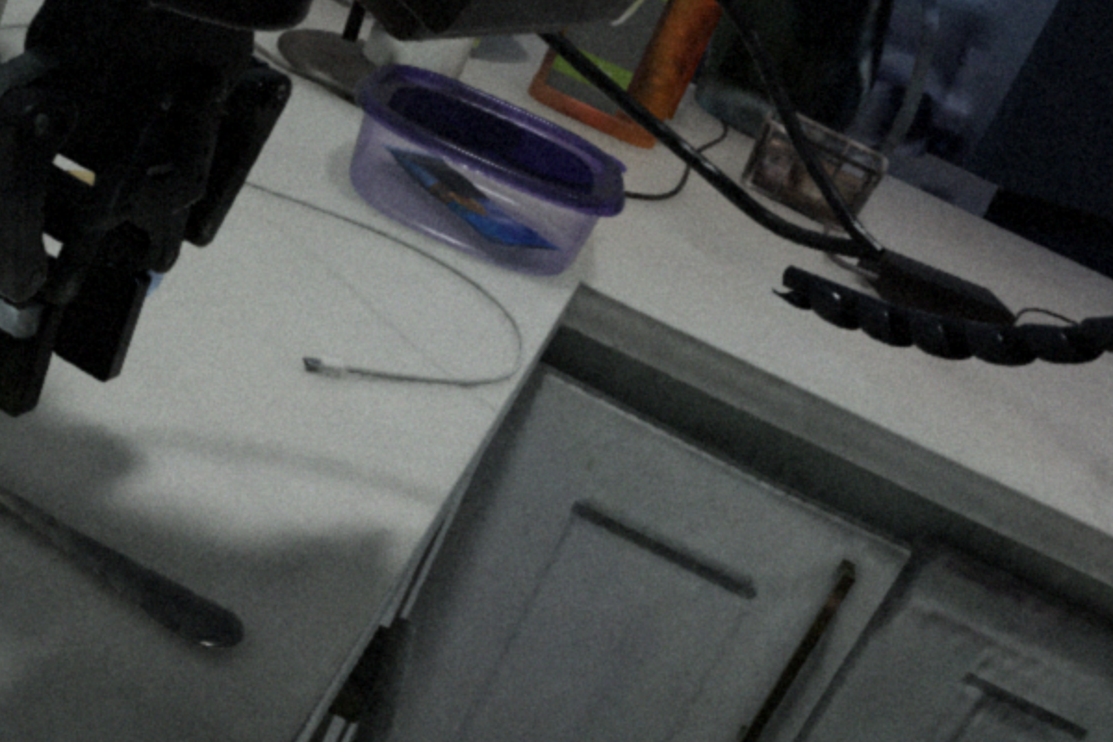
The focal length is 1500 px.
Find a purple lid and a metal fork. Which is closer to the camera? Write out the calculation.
Purple lid: pixel (505, 154), depth: about 89.0 cm
Metal fork: pixel (221, 627), depth: about 44.9 cm
Comparison: 44.9 < 89.0
Closer: metal fork
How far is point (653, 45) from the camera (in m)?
1.287
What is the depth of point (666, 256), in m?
1.044
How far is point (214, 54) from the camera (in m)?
0.413
